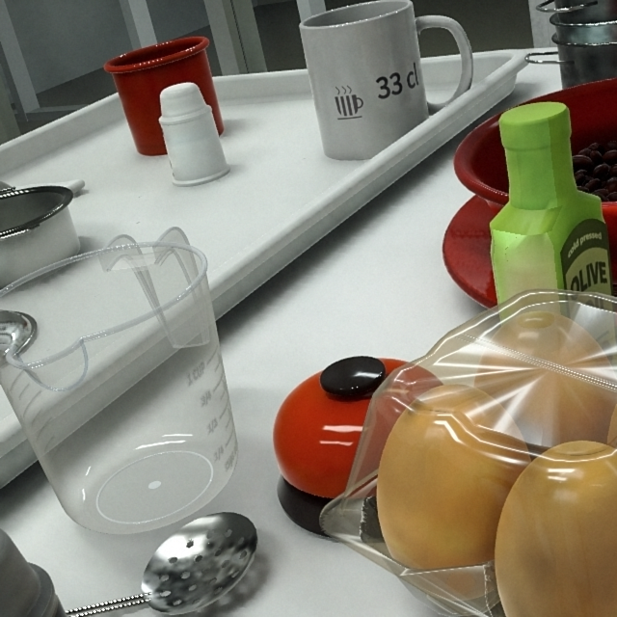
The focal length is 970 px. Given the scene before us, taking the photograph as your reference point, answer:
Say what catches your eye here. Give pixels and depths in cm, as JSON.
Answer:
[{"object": "white small bottle", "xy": [193, 138], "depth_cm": 70.9}, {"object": "green bottle", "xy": [542, 235], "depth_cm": 30.3}, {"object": "metal strainer spoon", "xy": [148, 585], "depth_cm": 31.9}, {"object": "clear measuring cup", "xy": [100, 442], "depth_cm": 32.0}, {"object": "white mug", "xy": [373, 102], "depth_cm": 67.3}]

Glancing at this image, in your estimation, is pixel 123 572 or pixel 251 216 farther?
pixel 251 216

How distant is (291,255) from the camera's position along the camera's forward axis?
54.7 centimetres

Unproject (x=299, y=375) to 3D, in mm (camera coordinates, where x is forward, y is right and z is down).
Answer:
(432, -4, 30)

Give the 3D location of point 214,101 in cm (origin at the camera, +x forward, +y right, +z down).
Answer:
(83.6, -8.1, -17.8)

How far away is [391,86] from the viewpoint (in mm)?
671

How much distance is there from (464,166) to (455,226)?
0.049 meters

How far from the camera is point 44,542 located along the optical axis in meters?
0.358

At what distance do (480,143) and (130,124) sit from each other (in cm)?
43.4

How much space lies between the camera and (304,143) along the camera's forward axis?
2.516 feet

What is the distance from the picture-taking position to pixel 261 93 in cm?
93.9

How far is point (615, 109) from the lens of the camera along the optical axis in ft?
1.659

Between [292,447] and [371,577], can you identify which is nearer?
[371,577]

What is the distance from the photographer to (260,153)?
2.510 feet

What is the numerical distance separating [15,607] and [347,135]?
50.2 centimetres

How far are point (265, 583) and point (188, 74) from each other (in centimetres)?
57.6

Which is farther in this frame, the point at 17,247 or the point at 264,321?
the point at 17,247

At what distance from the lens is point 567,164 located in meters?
0.305
